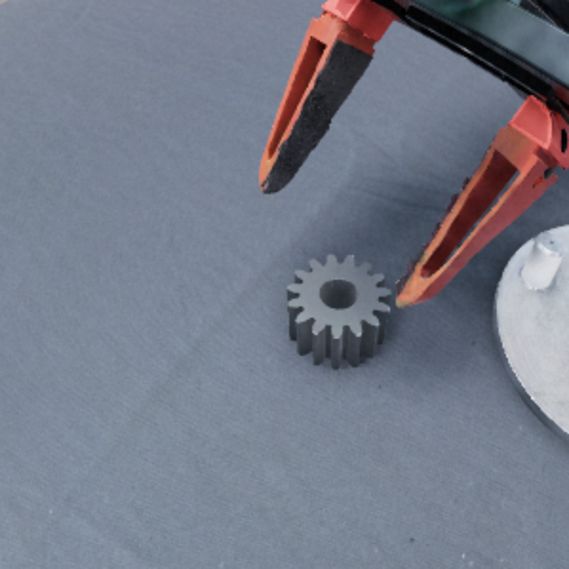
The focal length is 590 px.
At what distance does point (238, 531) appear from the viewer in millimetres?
205

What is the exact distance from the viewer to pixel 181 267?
283 millimetres

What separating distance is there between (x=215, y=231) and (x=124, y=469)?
0.415ft

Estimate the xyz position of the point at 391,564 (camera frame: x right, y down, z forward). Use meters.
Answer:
(0.037, 0.101, 0.193)

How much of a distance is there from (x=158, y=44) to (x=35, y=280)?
224mm

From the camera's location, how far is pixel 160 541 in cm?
20.4

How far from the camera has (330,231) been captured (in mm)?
293

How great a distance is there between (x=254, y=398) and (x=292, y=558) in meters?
0.07

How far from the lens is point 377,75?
38.1cm

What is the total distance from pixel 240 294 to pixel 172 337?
3.7 cm

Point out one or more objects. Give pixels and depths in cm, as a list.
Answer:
- gear (356,322): 22.8 cm
- silver round plate (529,320): 24.6 cm

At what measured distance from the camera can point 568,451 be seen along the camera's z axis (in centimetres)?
21.5

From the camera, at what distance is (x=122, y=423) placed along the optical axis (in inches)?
9.25

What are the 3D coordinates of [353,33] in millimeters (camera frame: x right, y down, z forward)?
(20, -87, 191)

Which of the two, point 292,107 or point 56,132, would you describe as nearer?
point 292,107

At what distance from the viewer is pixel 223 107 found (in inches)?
14.26
